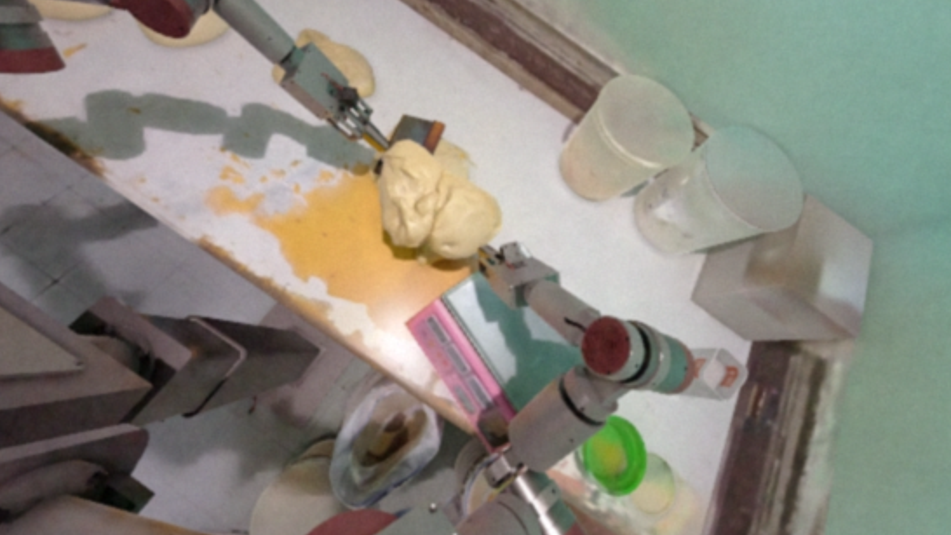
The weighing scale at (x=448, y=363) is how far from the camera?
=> 0.697 m
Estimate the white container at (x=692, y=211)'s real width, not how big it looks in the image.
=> 0.246 m
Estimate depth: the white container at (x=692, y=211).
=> 0.783 m
